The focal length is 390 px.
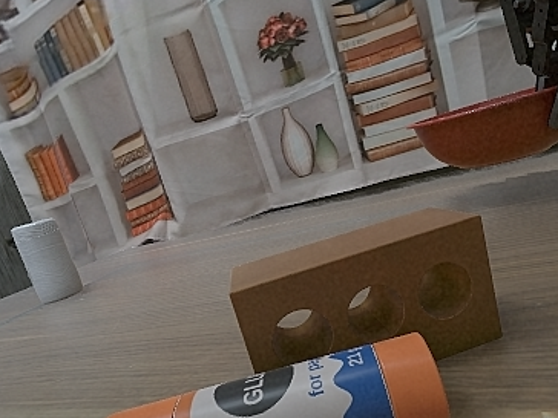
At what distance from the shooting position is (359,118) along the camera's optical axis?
2.142 feet

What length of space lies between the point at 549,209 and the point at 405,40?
41.7 cm

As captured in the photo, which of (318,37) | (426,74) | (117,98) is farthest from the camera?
(117,98)

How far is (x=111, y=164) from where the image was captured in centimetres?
89.4

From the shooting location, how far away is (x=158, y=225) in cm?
84.3

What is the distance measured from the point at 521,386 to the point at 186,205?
0.720m

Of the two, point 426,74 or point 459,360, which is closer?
point 459,360

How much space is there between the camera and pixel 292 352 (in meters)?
0.150

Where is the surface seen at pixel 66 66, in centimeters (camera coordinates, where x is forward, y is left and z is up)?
(87.8, 43.5, 29.1)

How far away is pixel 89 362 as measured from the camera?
0.258 m

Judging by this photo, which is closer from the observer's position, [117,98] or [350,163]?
[350,163]

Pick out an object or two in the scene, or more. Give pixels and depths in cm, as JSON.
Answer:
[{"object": "red bowl", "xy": [495, 140], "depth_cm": 31.0}, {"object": "white roll", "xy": [51, 254], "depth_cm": 50.1}]

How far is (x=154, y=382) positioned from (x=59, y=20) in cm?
89.2

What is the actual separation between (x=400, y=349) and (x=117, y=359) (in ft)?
0.664

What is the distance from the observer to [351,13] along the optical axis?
2.104ft

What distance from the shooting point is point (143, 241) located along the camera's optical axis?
2.879ft

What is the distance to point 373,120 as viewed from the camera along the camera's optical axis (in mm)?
651

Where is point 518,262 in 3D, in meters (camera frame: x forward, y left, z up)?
(0.212, -0.140, -0.032)
